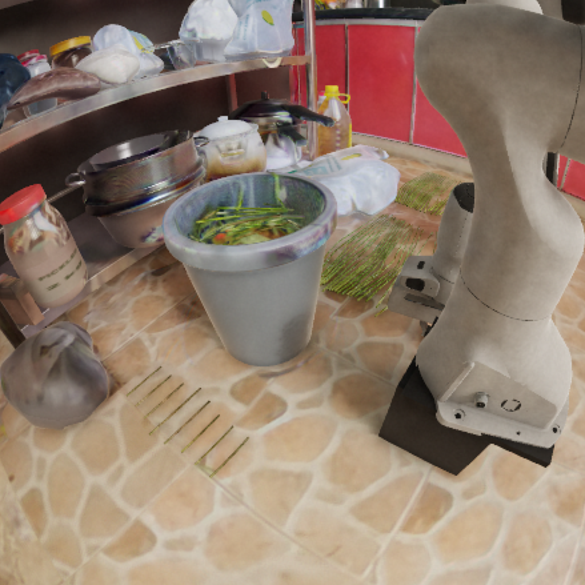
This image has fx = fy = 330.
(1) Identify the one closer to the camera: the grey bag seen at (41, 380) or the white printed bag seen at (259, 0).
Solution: The grey bag
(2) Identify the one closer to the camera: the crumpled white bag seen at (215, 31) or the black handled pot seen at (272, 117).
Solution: The crumpled white bag
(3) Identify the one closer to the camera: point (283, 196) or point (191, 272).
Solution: Point (191, 272)
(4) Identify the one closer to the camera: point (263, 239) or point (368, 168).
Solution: Point (263, 239)
